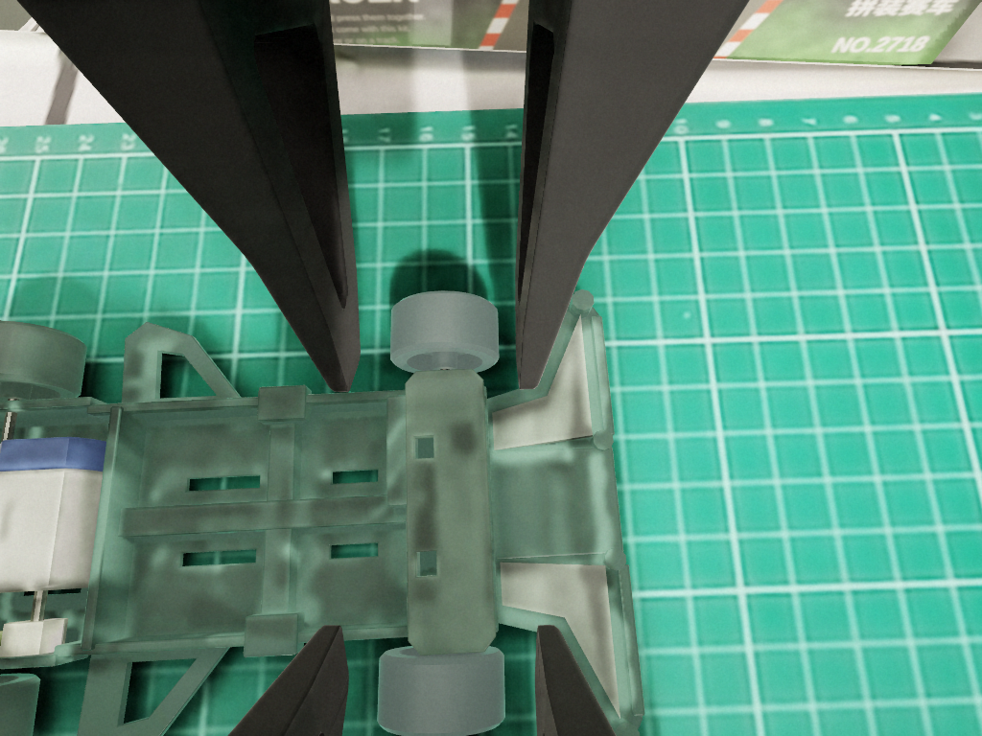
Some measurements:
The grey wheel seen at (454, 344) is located 0.05 m from the end effector's fingertips.
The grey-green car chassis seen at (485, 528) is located 0.02 m from the end effector's fingertips.
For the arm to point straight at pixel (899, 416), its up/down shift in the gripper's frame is 0.02 m up.
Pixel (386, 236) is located 0.09 m from the end effector's fingertips.
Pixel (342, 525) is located 0.03 m from the end effector's fingertips.
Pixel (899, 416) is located 0.10 m from the end effector's fingertips.
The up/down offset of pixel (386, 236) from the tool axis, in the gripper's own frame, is 0.05 m up.
